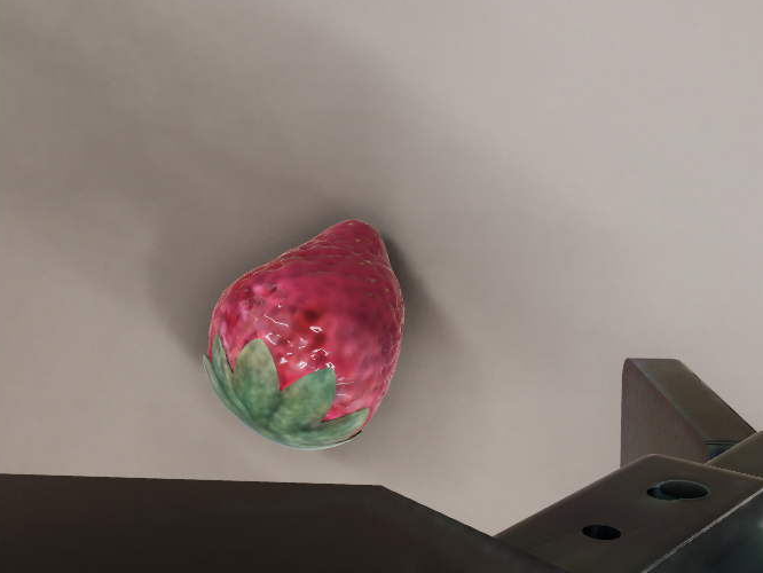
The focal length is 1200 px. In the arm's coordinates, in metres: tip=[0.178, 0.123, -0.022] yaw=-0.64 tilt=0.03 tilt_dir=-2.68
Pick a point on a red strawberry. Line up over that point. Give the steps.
Red strawberry: pixel (335, 330)
Spot straight below the gripper: (301, 385)
Offset right in the picture ≈ 0.005 m
Offset up in the picture ≈ 0.007 m
Picture right, in the arm's axes = (cos(yaw), sin(yaw)) = (cos(-0.64), sin(-0.64)) = (0.802, -0.597)
Picture up, in the arm's axes = (-sin(yaw), cos(yaw)) = (0.597, 0.802)
Move = offset right * picture right + offset up * picture up = 0.005 * (0.802, -0.597) + 0.007 * (0.597, 0.802) = (0.008, 0.003) m
New position = tip + move = (0.178, 0.123) + (0.008, 0.003) = (0.186, 0.126) m
Length of the move = sqrt(0.008^2 + 0.003^2) = 0.009 m
Lined up already (within 0.02 m)? 0.009 < 0.02, so yes
